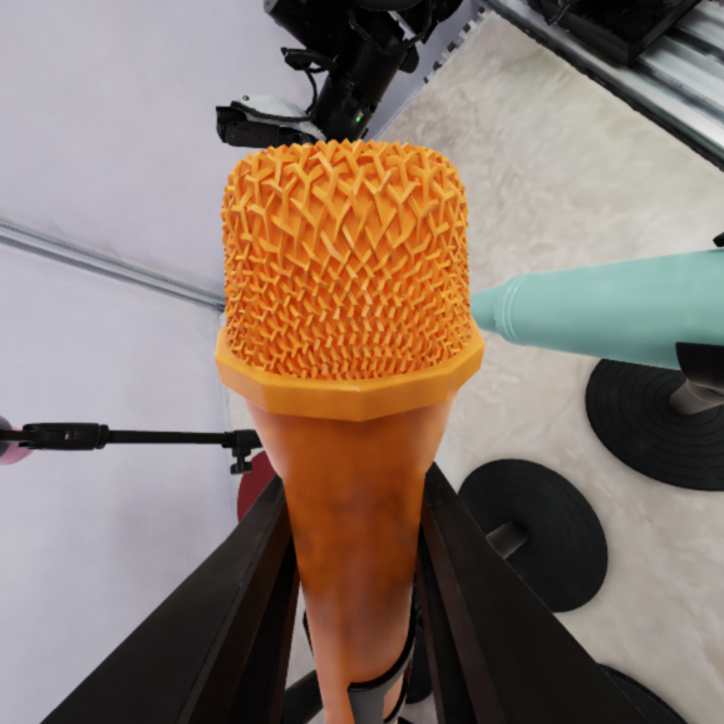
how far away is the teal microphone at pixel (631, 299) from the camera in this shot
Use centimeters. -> About 8.5 cm.
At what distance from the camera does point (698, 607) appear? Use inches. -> It's about 8.5 in away.
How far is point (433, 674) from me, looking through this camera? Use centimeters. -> Point (433, 674) sits about 7.7 cm away.
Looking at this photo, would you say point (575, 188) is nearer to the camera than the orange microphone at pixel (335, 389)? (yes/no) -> no
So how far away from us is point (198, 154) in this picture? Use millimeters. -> It's 523 mm away.
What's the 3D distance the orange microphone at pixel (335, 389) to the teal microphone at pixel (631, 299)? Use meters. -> Close to 0.088 m.
